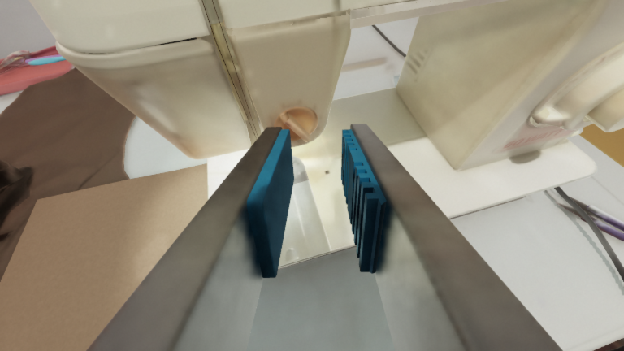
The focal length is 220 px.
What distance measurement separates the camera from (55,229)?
0.265m

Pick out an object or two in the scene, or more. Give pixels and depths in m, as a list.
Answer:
- black power cord (607, 248): 0.227 m

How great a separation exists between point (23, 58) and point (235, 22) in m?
0.688

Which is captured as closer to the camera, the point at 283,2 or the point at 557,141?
the point at 283,2

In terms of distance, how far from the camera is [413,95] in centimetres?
24.8

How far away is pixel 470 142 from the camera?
185 millimetres

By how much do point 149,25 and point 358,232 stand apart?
0.081 metres

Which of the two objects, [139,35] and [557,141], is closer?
[139,35]

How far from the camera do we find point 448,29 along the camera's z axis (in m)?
0.175

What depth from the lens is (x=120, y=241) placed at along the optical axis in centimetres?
25.5

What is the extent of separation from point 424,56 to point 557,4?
110mm

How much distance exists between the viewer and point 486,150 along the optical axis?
19.6 cm

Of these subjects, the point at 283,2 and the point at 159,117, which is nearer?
the point at 283,2

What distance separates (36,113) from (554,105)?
0.684m

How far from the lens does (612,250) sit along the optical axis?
0.225 meters

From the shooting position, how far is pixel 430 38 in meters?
0.197

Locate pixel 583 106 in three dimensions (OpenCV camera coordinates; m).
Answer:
(0.171, -0.043, 0.138)

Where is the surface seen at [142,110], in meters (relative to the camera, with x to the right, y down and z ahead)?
(-0.071, -0.027, 0.092)
